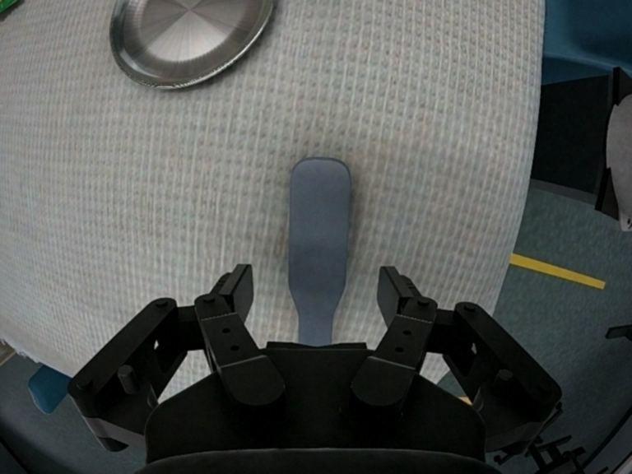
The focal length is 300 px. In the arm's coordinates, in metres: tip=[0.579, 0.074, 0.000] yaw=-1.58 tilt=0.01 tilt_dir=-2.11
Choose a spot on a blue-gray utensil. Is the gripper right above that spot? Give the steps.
Blue-gray utensil: pixel (308, 198)
Going straight down, the gripper lands at: (315, 253)
Gap right in the picture ≈ -0.004 m
Gap up in the picture ≈ 0.037 m
Picture right, in the arm's axes = (cos(yaw), sin(yaw)) = (cos(-1.58), sin(-1.58)) = (-0.009, -1.000)
Picture up, in the arm's axes = (-sin(yaw), cos(yaw)) = (1.000, -0.009)
Move = gap right × picture right + gap up × picture up = -0.004 × (-0.009, -1.000) + 0.037 × (1.000, -0.009) = (0.037, 0.004) m
Target = tip + move = (0.579, 0.074) + (0.037, 0.004) = (0.616, 0.078) m
Length of the move = √(0.037² + 0.004²) = 0.037 m
Lined up (within 0.02 m)? 0.037 ≥ 0.02, so no
